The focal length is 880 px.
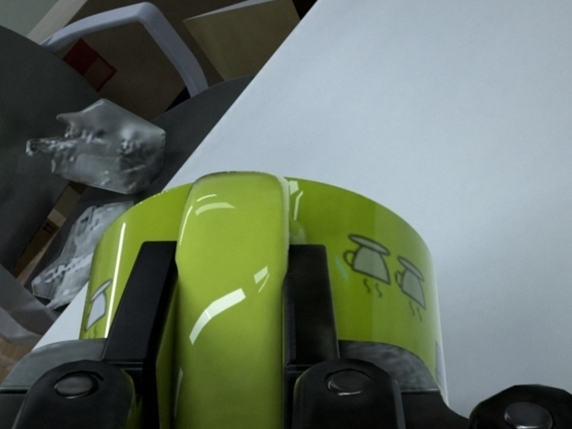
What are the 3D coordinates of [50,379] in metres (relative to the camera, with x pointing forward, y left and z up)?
(0.097, 0.026, -0.018)

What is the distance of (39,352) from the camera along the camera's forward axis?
0.112m

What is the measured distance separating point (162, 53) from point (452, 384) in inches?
67.78

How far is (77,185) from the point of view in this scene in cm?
181.5

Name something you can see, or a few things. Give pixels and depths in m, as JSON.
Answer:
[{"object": "crumpled bag", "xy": [97, 134], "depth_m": 1.449}]

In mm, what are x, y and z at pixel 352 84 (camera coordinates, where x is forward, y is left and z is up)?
(449, -34, 66)

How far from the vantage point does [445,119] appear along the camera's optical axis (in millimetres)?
363

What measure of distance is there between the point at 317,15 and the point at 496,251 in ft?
1.003

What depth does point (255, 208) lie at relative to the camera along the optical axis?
0.136m

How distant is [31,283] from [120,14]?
493 mm

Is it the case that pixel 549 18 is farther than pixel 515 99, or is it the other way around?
pixel 549 18

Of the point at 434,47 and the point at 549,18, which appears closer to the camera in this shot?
the point at 549,18

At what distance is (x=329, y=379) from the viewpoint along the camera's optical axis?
0.097 meters

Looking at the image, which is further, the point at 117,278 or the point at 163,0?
the point at 163,0

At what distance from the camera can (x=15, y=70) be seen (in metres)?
1.624

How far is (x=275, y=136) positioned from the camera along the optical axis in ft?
1.552

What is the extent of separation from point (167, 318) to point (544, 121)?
232mm

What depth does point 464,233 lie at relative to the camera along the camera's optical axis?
0.304 metres
